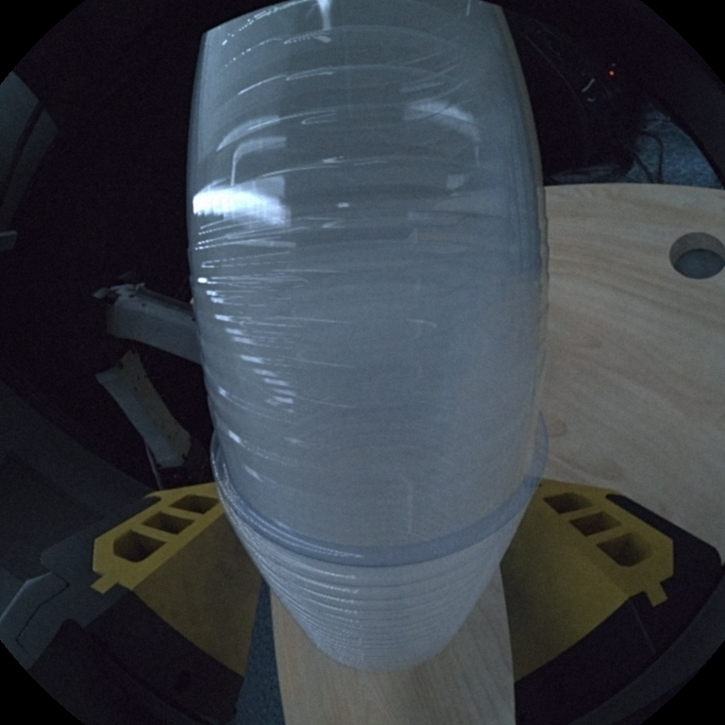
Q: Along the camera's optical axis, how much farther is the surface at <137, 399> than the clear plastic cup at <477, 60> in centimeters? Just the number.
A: 34.7
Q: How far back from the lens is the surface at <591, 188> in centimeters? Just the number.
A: 24.0
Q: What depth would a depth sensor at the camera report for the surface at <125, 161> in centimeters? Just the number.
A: 100.0
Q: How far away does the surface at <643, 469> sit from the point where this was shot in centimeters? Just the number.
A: 11.1
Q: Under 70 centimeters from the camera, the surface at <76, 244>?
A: no
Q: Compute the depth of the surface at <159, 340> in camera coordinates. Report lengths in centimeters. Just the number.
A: 32.1
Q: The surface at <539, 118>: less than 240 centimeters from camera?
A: yes
